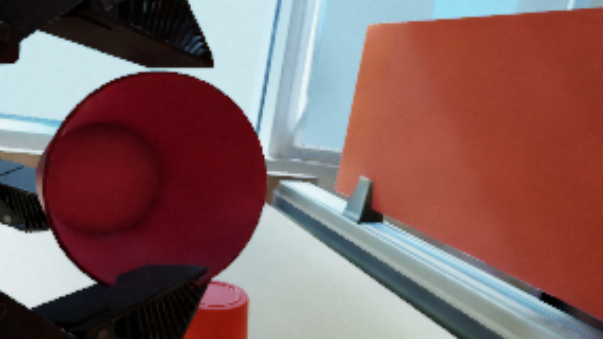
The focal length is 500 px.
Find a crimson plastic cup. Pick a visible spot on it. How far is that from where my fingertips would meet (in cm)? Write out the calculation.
Where the fingertips would meet: at (193, 180), depth ≈ 19.7 cm
Crimson plastic cup: at (125, 212), depth ≈ 23.2 cm
Forward = object depth − fingertip depth = 23.2 − 19.7 = 3.5 cm
Right of the fingertips ≈ -4.3 cm
Down from the fingertips ≈ 1.7 cm
Straight-line distance = √(forward² + right² + down²) = √(3.5² + (-4.3)² + 1.7²) = 5.8 cm
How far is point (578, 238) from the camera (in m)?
0.50
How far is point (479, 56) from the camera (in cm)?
64.2
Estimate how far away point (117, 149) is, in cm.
23.0
